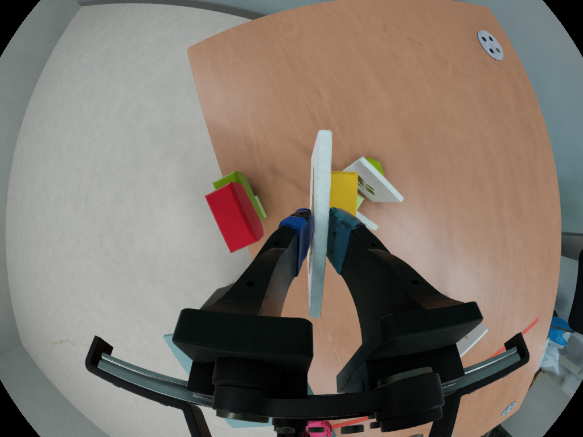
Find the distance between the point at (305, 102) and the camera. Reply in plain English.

That's 29.5 centimetres.

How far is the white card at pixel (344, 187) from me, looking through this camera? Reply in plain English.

The camera is 17.0 centimetres from the white card at pixel (344, 187).

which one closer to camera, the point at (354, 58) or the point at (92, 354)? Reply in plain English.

Going with the point at (92, 354).

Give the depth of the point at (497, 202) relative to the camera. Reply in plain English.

That's 29.4 centimetres.

